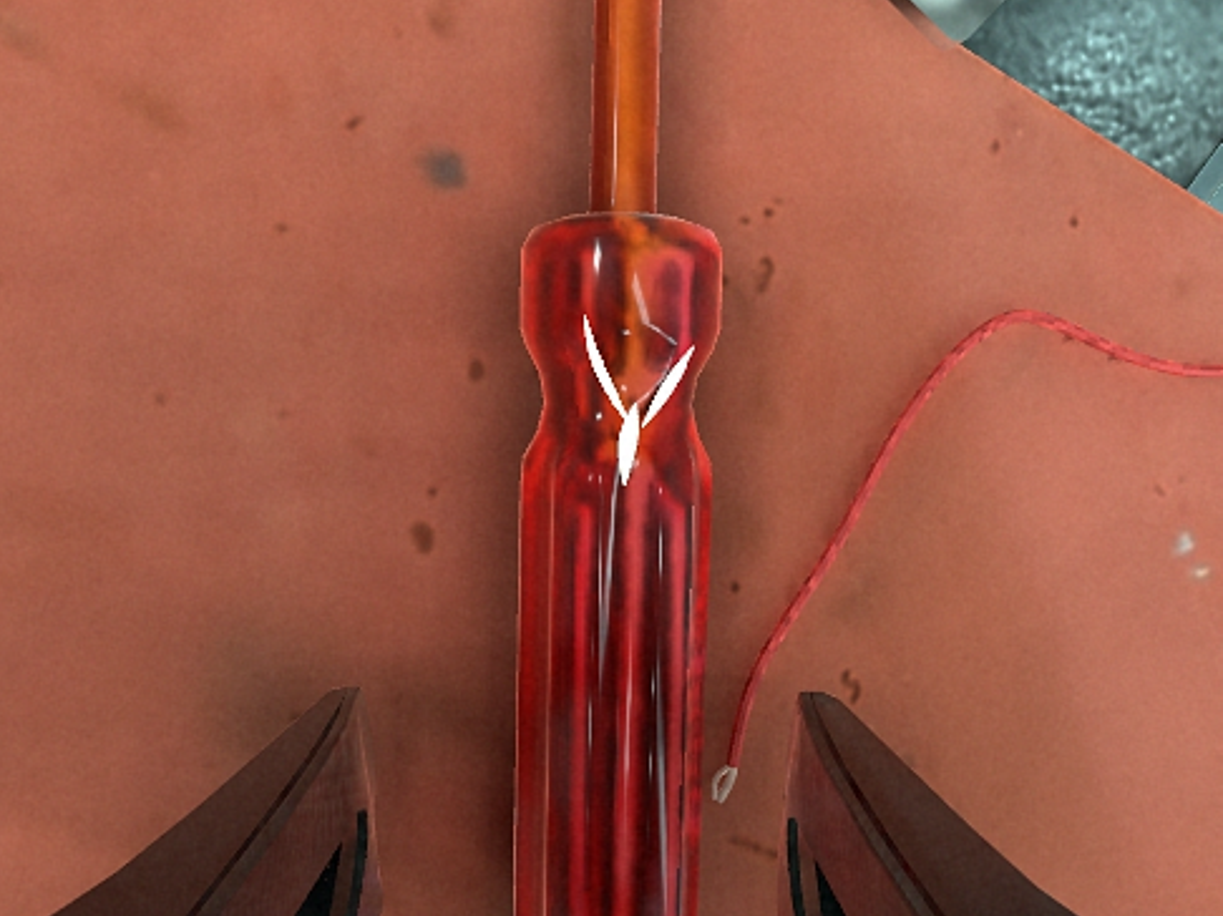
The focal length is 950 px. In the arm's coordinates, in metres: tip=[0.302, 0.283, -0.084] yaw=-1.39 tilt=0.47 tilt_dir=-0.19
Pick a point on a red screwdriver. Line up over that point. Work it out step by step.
Red screwdriver: pixel (620, 559)
Where the gripper would land: (553, 699)
Gap right in the image ≈ 0.004 m
Gap up in the image ≈ 0.020 m
Image right, in the arm's axes = (cos(yaw), sin(yaw)) = (cos(-1.39), sin(-1.39)) = (0.180, -0.984)
Image up, in the arm's axes = (-sin(yaw), cos(yaw)) = (0.984, 0.180)
Move = gap right * image right + gap up * image up = 0.004 * (0.180, -0.984) + 0.020 * (0.984, 0.180) = (0.020, 0.000) m
Target = tip + move = (0.302, 0.283) + (0.020, 0.000) = (0.322, 0.283) m
Distance to move = sqrt(0.020^2 + 0.000^2) = 0.02000 m
Lined up before the move (within 0.02 m)? 0.02000 >= 0.02, so no
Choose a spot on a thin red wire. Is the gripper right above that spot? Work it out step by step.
Thin red wire: pixel (1196, 373)
Where the gripper would land: (553, 699)
Gap right in the image ≈ 0.084 m
Gap up in the image ≈ 0.038 m
Image right, in the arm's axes = (cos(yaw), sin(yaw)) = (cos(-1.39), sin(-1.39)) = (0.180, -0.984)
Image up, in the arm's axes = (-sin(yaw), cos(yaw)) = (0.984, 0.180)
Move = gap right * image right + gap up * image up = 0.084 * (0.180, -0.984) + 0.038 * (0.984, 0.180) = (0.053, -0.076) m
Target = tip + move = (0.302, 0.283) + (0.053, -0.076) = (0.355, 0.207) m
Distance to move = sqrt(0.053^2 + (-0.076)^2) = 0.093 m
Lined up (within 0.02 m)? 0.093 >= 0.02, so no
